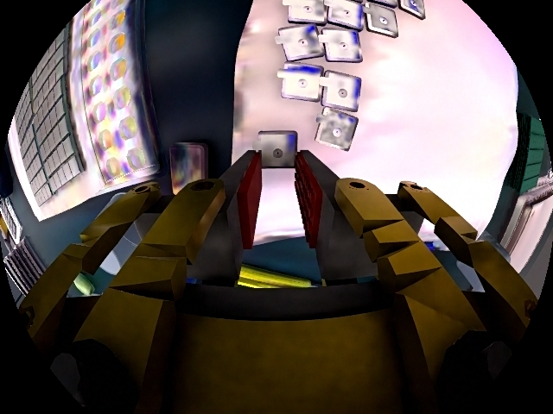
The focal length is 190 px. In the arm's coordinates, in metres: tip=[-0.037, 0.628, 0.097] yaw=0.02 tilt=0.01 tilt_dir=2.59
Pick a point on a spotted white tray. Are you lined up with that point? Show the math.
Spotted white tray: at (129, 111)
Where the gripper would land: (278, 167)
Gap right in the picture ≈ -0.125 m
Gap up in the picture ≈ 0.051 m
Picture right, in the arm's axes = (cos(yaw), sin(yaw)) = (cos(0.02), sin(0.02)) = (1.000, 0.020)
Picture up, in the arm's axes = (-sin(yaw), cos(yaw)) = (-0.020, 1.000)
Move = gap right * picture right + gap up * picture up = -0.125 * (1.000, 0.020) + 0.051 * (-0.020, 1.000) = (-0.126, 0.048) m
Target = tip + move = (-0.037, 0.628) + (-0.126, 0.048) = (-0.163, 0.676) m
Length of the move = sqrt((-0.126)^2 + 0.048^2) = 0.135 m
Lined up (within 0.02 m)? 0.135 >= 0.02, so no
